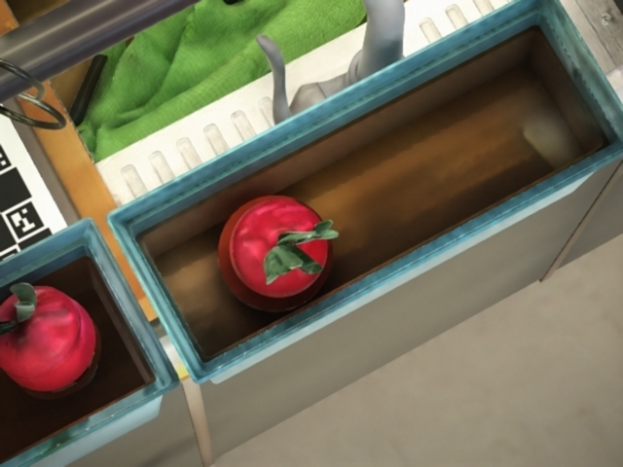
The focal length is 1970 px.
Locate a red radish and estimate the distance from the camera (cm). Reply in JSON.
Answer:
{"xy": [37, 334], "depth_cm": 95.8}

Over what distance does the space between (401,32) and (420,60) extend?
0.018m

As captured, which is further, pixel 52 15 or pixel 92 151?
pixel 92 151

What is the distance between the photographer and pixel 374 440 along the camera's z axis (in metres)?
1.706

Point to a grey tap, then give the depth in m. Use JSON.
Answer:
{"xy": [280, 105], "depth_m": 1.111}

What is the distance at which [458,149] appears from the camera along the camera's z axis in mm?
1063

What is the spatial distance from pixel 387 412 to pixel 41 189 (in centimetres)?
65.7

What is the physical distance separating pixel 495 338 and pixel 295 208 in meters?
0.766

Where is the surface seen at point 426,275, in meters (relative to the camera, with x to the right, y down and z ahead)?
(0.080, 0.029, 1.358)

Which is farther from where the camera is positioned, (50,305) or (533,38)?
(533,38)

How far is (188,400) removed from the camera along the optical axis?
130.1 centimetres

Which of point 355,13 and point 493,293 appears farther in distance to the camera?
point 493,293

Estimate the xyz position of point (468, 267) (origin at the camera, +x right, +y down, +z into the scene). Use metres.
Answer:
(0.114, 0.024, 1.425)

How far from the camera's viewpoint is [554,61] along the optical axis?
103.6 centimetres

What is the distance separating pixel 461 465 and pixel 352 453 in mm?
95

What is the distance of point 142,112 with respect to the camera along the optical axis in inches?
49.34

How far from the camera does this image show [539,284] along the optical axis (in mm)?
1741

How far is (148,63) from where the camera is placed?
4.103 ft

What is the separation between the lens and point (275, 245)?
977 mm
